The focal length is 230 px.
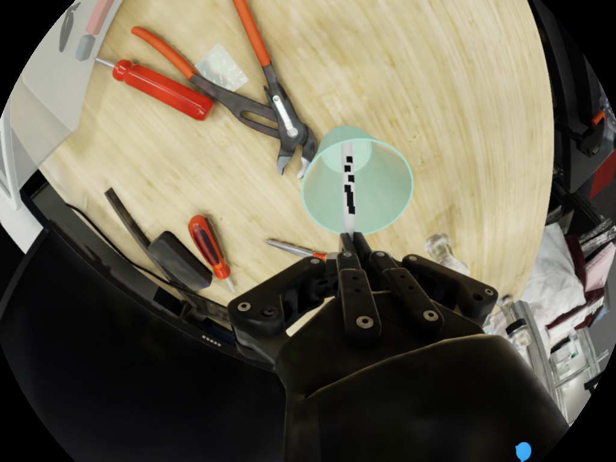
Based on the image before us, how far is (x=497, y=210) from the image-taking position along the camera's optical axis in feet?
0.803

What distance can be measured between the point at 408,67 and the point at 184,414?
58.7 centimetres

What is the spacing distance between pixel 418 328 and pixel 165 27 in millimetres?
288

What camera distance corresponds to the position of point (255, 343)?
0.254ft

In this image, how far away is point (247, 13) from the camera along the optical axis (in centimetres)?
11.5

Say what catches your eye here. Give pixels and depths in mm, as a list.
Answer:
- pliers (290, 136): 190 mm
- black whiteboard eraser (179, 257): 296 mm
- red handled screwdriver (200, 234): 252 mm

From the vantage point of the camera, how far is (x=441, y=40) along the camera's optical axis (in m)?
0.126

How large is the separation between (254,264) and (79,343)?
0.317 metres

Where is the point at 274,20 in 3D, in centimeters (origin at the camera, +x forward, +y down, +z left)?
(12.8, -17.6, 2.8)

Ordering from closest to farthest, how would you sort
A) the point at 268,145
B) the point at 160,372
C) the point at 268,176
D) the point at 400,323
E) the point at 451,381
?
1. the point at 451,381
2. the point at 400,323
3. the point at 268,145
4. the point at 268,176
5. the point at 160,372

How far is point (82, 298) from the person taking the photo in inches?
7.95

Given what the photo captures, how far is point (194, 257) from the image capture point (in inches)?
12.79

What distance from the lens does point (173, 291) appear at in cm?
41.1

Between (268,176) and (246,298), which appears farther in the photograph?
(268,176)

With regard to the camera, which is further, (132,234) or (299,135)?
(132,234)

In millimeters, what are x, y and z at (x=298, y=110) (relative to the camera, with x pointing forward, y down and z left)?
(186, -110, 9)

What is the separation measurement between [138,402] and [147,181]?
13.81 inches

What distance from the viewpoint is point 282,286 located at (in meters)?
0.096
